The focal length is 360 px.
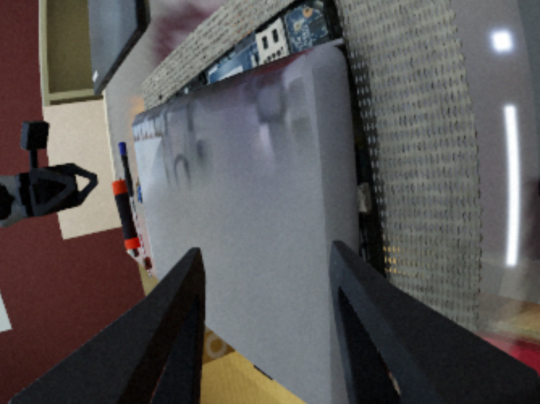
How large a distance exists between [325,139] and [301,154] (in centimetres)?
1.8

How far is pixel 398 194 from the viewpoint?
0.176 meters

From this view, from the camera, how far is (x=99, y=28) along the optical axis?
0.537 m

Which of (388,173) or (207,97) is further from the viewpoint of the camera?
(207,97)

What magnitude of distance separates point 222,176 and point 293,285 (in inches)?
3.82

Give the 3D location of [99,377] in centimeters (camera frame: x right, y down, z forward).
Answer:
(-2.8, 2.9, 5.0)

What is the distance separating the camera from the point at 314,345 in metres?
0.211

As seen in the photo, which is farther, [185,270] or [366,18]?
[366,18]

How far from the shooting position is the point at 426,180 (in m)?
0.161

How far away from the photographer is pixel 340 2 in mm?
176

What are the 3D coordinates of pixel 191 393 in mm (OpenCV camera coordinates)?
(-21, 53, 89)

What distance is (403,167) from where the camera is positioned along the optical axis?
0.557 feet

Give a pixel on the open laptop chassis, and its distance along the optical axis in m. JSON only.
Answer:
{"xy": [261, 47], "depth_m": 0.219}

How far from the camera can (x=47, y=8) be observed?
4.589 ft

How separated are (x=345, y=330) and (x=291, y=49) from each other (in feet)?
0.534

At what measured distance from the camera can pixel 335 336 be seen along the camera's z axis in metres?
0.197

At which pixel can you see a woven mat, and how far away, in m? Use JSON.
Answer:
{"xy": [157, 92], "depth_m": 0.422}

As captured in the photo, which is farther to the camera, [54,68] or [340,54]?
[54,68]

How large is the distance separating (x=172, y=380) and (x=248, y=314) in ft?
0.616
